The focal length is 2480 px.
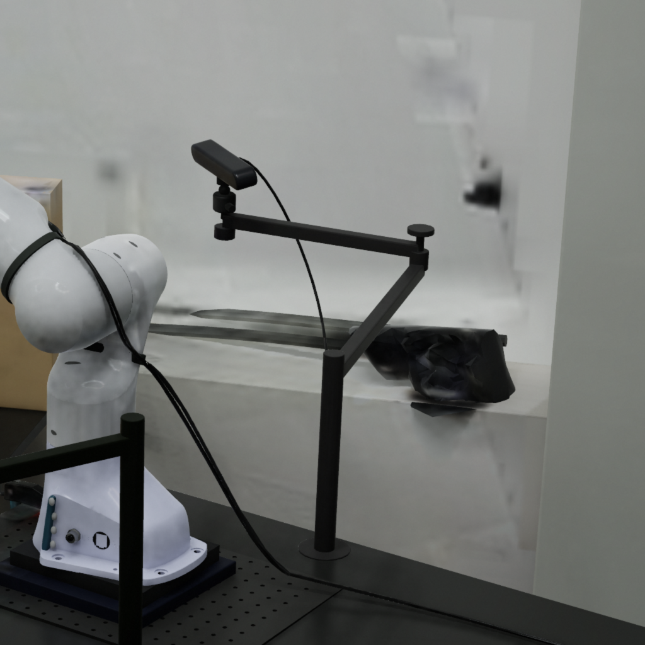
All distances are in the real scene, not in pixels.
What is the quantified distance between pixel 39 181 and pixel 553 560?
1077 mm

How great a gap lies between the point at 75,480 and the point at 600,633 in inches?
26.53

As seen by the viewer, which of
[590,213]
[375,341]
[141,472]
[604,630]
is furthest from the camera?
[375,341]

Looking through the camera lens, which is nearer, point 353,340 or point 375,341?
point 353,340

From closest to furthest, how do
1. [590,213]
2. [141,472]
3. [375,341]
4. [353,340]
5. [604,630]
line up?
1. [141,472]
2. [604,630]
3. [353,340]
4. [590,213]
5. [375,341]

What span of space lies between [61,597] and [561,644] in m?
0.615

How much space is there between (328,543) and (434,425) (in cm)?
109.7

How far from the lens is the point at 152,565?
305.7 cm

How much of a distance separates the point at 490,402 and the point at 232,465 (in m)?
0.480

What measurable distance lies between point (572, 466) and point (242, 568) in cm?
110.0

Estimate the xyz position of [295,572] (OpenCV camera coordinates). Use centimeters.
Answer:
(-3.4, 32.0, 318.1)

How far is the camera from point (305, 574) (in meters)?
3.177

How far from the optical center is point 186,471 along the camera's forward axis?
4444mm

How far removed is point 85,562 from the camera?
306.9 centimetres

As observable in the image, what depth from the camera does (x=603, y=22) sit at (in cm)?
389.6

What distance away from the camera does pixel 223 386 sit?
4363 millimetres

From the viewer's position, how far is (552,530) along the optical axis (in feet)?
13.765

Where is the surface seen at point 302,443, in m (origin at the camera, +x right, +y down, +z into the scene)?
(-0.035, 0.213, 4.376)

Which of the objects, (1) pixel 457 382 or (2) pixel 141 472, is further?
(1) pixel 457 382

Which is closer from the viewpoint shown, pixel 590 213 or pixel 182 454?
pixel 590 213

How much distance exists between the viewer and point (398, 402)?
14.135ft

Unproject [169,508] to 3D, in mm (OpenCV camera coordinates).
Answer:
(-191, 231, 3089)

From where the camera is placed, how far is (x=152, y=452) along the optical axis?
444.3cm
